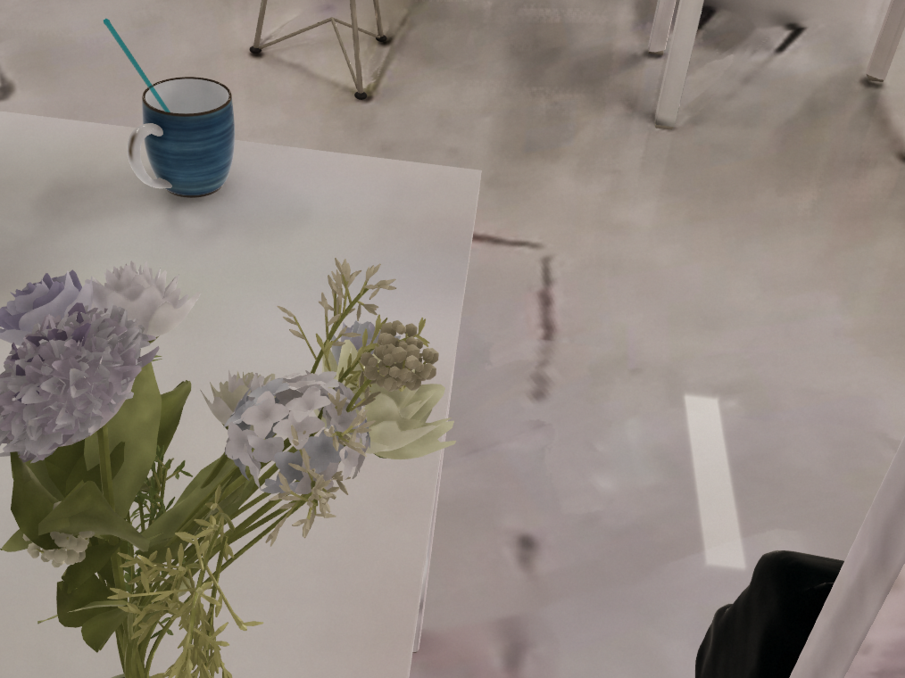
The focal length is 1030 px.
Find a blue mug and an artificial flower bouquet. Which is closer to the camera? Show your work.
Blue mug: at (198, 150), depth ≈ 92.7 cm
Artificial flower bouquet: at (105, 401), depth ≈ 33.6 cm
Comparison: 33.6 < 92.7
Closer to the camera: artificial flower bouquet
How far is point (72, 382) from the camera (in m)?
0.332
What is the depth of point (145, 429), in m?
0.411
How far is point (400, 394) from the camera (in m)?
0.383
